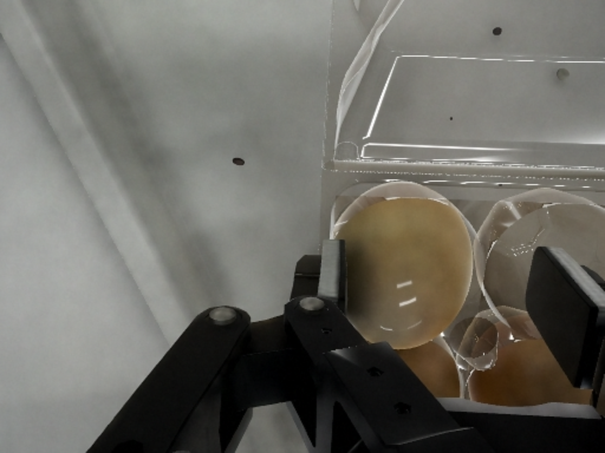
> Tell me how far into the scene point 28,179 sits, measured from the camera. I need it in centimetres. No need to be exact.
22
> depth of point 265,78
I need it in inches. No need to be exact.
8
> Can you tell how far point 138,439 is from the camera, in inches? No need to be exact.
3
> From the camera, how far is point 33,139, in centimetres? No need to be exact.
21
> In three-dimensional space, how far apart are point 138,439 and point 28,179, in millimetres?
167
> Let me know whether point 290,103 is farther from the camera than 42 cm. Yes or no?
no
